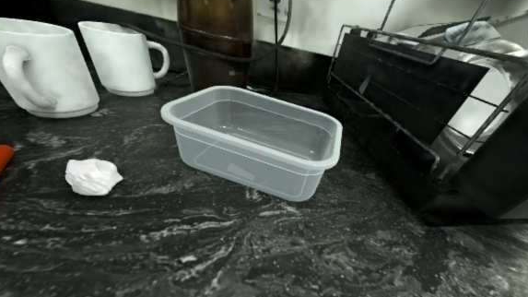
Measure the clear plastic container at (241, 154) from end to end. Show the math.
Actual size ≈ 17.1 cm
Edges: (161, 108), (333, 165)
Apparent size = √((333 - 161)² + (165 - 108)²) = 181 px
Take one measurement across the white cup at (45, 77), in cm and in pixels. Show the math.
Actual size ≈ 11.5 cm
Edges: (45, 23), (45, 117)
Apparent size = 117 - 23 = 94 px
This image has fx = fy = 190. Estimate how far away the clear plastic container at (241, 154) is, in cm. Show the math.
Depth = focal length × actual size / apparent size = 190 × 17.1 / 181 = 18.0 cm
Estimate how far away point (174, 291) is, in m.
0.129
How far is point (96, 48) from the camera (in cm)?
27.5
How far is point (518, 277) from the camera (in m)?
0.196
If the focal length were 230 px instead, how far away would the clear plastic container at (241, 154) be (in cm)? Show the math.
Depth = focal length × actual size / apparent size = 230 × 17.1 / 181 = 21.7 cm
